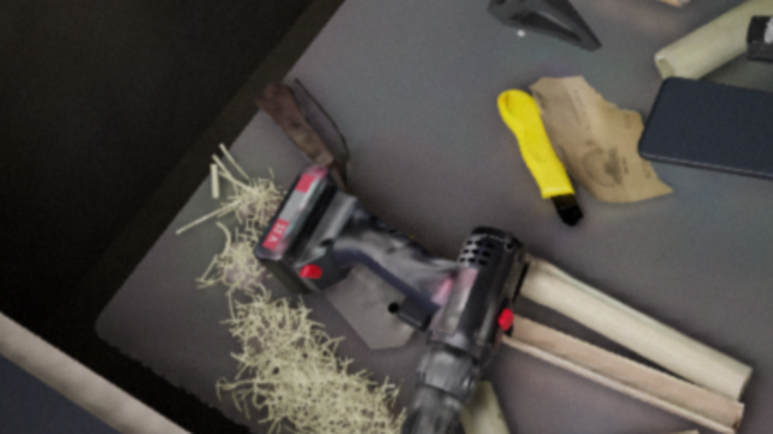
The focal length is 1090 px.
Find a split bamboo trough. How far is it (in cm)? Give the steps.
Location: (722, 410)
Edges: (513, 330), (740, 421)
Span in the image = √((740 - 513)² + (421 - 330)²) = 245 px
Real span ≈ 19.6 cm
Distance = focal length · real span / span in the image = 1090 · 19.6 / 245 = 87.2 cm
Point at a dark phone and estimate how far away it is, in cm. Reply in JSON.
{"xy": [702, 118], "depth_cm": 88.4}
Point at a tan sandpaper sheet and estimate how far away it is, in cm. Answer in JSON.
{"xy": [602, 127], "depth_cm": 103.3}
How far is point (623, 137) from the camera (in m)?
1.023
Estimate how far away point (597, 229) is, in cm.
97.2
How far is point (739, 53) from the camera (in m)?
1.048
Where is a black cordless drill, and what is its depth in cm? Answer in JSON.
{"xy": [462, 310], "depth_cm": 85.0}
